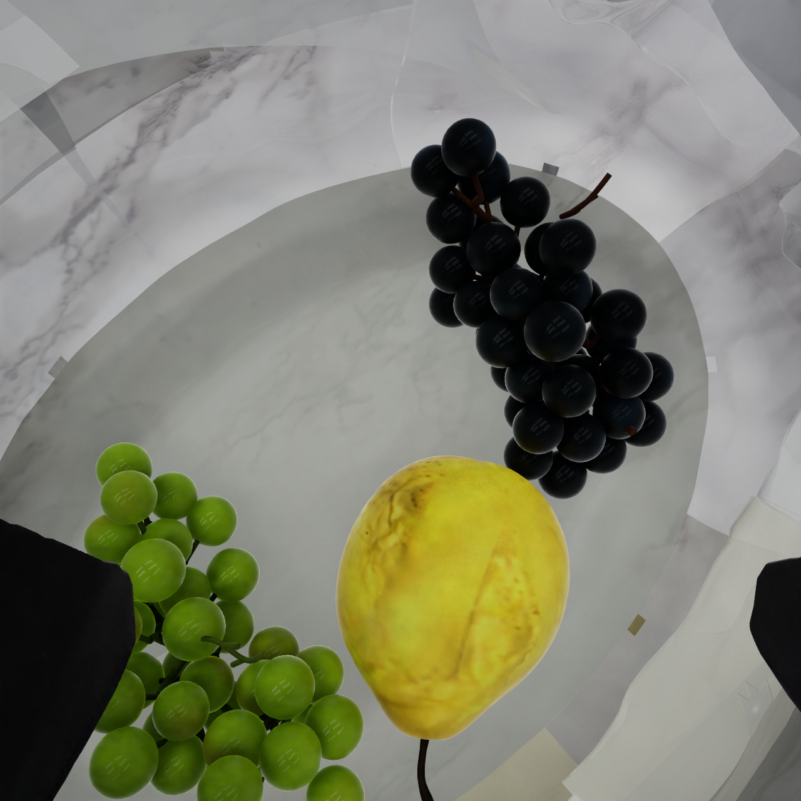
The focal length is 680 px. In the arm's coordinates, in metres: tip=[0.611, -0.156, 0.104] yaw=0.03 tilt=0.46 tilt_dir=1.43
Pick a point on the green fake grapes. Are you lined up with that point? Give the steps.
Green fake grapes: pixel (288, 688)
Going straight down, the gripper lands at: (395, 514)
Error right in the picture ≈ -0.031 m
Error up in the picture ≈ -0.049 m
Picture right, in the arm's axes = (cos(yaw), sin(yaw)) = (cos(0.03), sin(0.03)) = (1.000, 0.030)
Picture up, in the arm's axes = (-sin(yaw), cos(yaw)) = (-0.030, 1.000)
Move = error right × picture right + error up × picture up = -0.031 × (1.000, 0.030) + (-0.049) × (-0.030, 1.000) = (-0.030, -0.050) m
New position = tip + move = (0.611, -0.156) + (-0.030, -0.050) = (0.581, -0.206) m
Length of the move = √((-0.030)² + (-0.050)²) = 0.058 m
Lined up (within 0.02 m)? 0.058 ≥ 0.02, so no
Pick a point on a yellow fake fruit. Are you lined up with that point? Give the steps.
Yellow fake fruit: pixel (469, 542)
Going straight down, the gripper lands at: (395, 514)
Error right in the picture ≈ 0.021 m
Error up in the picture ≈ -0.007 m
Picture right, in the arm's axes = (cos(yaw), sin(yaw)) = (cos(0.03), sin(0.03)) = (1.000, 0.030)
Picture up, in the arm's axes = (-sin(yaw), cos(yaw)) = (-0.030, 1.000)
Move = error right × picture right + error up × picture up = 0.021 × (1.000, 0.030) + (-0.007) × (-0.030, 1.000) = (0.021, -0.006) m
New position = tip + move = (0.611, -0.156) + (0.021, -0.006) = (0.632, -0.162) m
Length of the move = √(0.021² + (-0.006)²) = 0.022 m
Lined up (within 0.02 m)? 0.022 ≥ 0.02, so no
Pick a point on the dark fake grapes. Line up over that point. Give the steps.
Dark fake grapes: pixel (511, 331)
Going straight down, the gripper lands at: (395, 514)
Error right in the picture ≈ 0.039 m
Error up in the picture ≈ 0.060 m
Picture right, in the arm's axes = (cos(yaw), sin(yaw)) = (cos(0.03), sin(0.03)) = (1.000, 0.030)
Picture up, in the arm's axes = (-sin(yaw), cos(yaw)) = (-0.030, 1.000)
Move = error right × picture right + error up × picture up = 0.039 × (1.000, 0.030) + 0.060 × (-0.030, 1.000) = (0.037, 0.061) m
New position = tip + move = (0.611, -0.156) + (0.037, 0.061) = (0.648, -0.095) m
Length of the move = √(0.037² + 0.061²) = 0.071 m
Lined up already (within 0.02 m)? 0.071 ≥ 0.02, so no
